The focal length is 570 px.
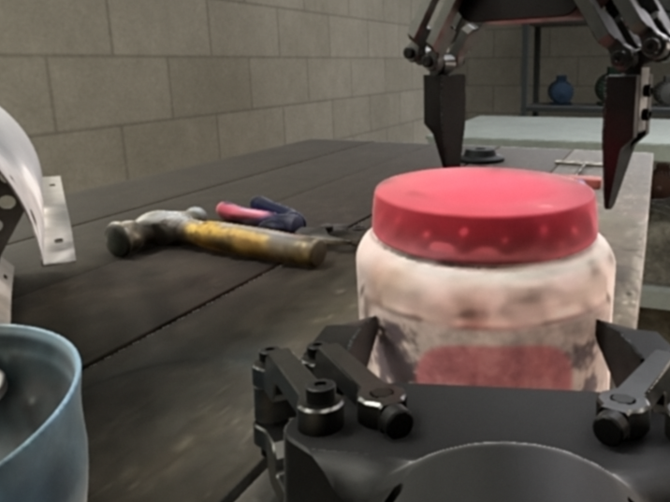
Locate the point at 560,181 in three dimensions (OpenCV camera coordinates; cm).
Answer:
(10.4, -3.1, 24.8)

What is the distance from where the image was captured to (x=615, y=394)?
0.121 metres

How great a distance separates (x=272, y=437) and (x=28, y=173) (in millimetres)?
285

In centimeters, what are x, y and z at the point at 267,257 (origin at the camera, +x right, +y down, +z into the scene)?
(-5.7, 0.4, 53.0)

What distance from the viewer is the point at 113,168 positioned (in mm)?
1783

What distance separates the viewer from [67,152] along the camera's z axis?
1.655 metres

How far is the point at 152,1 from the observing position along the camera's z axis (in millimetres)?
1798

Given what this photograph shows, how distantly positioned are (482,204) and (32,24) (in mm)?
1624

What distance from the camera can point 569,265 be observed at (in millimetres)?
210

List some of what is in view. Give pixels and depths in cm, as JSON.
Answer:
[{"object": "yellow handled hammer", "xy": [149, 224], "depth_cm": 58.3}]

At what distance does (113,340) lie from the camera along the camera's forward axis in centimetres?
40.7

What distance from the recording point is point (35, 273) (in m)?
0.548

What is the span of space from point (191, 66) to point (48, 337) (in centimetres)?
187.2

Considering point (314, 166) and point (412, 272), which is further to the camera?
point (314, 166)

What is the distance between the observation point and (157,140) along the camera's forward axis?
1901 millimetres

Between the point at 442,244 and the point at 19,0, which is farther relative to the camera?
the point at 19,0

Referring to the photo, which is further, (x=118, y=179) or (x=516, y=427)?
(x=118, y=179)

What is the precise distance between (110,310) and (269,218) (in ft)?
0.634
